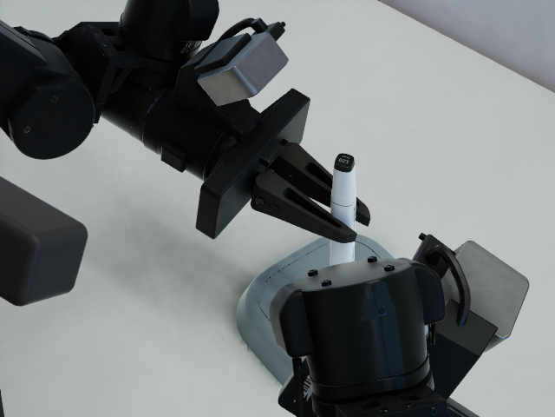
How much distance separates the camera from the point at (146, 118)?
Approximately 109.7 centimetres.
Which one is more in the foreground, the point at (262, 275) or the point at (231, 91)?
That would be the point at (231, 91).
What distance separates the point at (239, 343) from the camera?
Somewhere near 118.1 centimetres.
